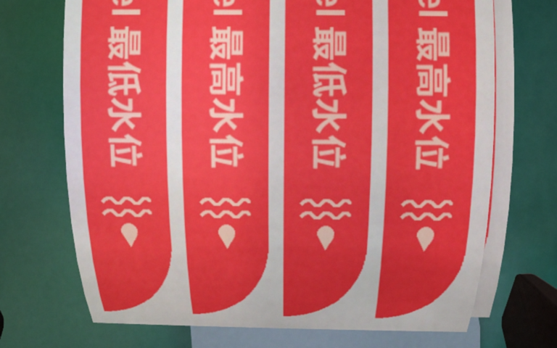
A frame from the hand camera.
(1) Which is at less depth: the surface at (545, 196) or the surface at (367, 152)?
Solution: The surface at (367, 152).
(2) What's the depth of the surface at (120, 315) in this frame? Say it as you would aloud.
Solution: One hundred fifteen millimetres.
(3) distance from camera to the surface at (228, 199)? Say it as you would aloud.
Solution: One hundred two millimetres.
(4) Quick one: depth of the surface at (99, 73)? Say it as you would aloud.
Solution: One hundred millimetres.
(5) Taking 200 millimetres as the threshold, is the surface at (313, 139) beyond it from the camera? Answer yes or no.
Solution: No.
